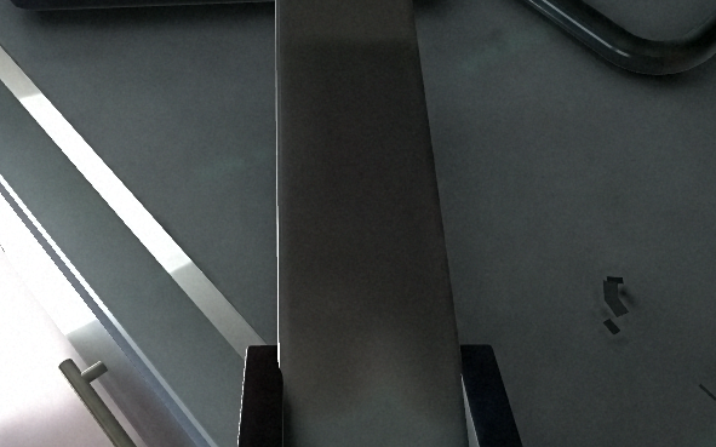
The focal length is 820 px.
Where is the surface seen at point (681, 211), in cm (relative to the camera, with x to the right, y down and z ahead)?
(9.8, -0.3, 25.6)

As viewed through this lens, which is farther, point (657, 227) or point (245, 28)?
point (245, 28)

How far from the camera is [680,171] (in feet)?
0.87

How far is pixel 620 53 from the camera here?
0.925 ft

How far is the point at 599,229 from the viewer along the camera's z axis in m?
0.25

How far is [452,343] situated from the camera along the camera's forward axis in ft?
0.50

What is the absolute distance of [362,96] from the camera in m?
0.19

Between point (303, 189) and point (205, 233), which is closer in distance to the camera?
point (303, 189)

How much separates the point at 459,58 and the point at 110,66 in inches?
4.68

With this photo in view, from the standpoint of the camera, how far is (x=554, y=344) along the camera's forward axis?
0.743 ft

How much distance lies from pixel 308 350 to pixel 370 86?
6.8 cm

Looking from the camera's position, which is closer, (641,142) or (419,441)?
(419,441)

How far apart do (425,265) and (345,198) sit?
0.88 inches

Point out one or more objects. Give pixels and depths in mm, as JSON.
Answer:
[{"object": "long grey box", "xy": [379, 308], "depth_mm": 156}]

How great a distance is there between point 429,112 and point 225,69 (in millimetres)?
70

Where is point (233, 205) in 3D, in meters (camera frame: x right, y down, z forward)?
(-0.038, -0.005, 0.247)

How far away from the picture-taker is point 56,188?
493 millimetres

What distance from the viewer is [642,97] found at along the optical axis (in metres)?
0.28
